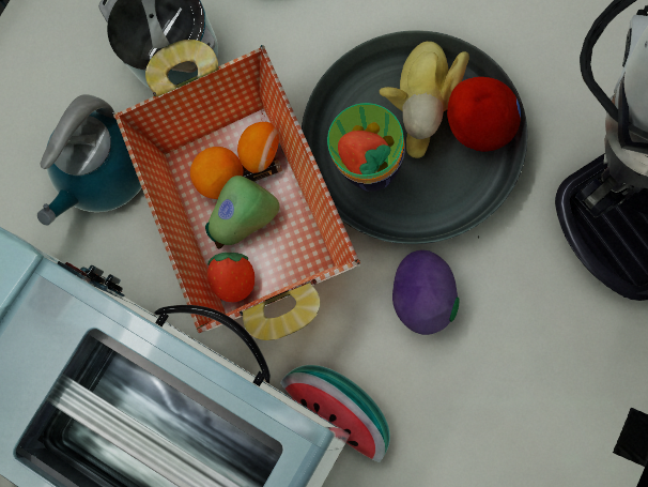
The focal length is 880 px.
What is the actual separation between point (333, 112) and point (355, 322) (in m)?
0.245

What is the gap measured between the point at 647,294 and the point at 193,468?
493mm

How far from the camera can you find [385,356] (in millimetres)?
965

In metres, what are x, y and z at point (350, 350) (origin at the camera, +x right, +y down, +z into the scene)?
(0.029, 0.117, 0.970)

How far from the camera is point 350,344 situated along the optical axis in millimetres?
972

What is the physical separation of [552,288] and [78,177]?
1.749 ft

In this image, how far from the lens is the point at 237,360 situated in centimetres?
98.1

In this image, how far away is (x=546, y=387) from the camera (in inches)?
37.01

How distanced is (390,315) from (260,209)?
7.27 inches

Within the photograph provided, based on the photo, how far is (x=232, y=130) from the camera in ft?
3.380

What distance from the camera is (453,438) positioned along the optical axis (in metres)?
0.940

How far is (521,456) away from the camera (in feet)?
3.046

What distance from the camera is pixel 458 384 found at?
0.951 meters

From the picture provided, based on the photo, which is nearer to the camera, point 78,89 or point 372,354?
point 372,354

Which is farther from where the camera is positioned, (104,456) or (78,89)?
(78,89)

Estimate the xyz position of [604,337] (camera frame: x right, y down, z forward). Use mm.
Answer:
(298, 100, 945)

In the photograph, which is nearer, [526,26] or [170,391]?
[170,391]
